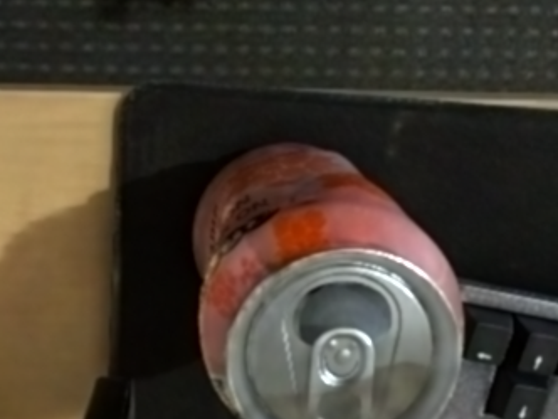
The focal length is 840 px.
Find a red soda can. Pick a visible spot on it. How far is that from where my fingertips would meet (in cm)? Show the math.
Where the fingertips would meet: at (353, 400), depth ≈ 17.1 cm
Red soda can: at (384, 369), depth ≈ 19.6 cm
Ahead = object depth − fingertip depth = 19.6 − 17.1 = 2.5 cm
Right of the fingertips ≈ 1.1 cm
Down from the fingertips ≈ -0.3 cm
Distance = √(ahead² + right² + down²) = √(2.5² + 1.1² + (-0.3)²) = 2.7 cm
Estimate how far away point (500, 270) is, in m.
0.310
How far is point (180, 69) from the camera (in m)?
1.052
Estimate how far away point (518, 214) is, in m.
0.304
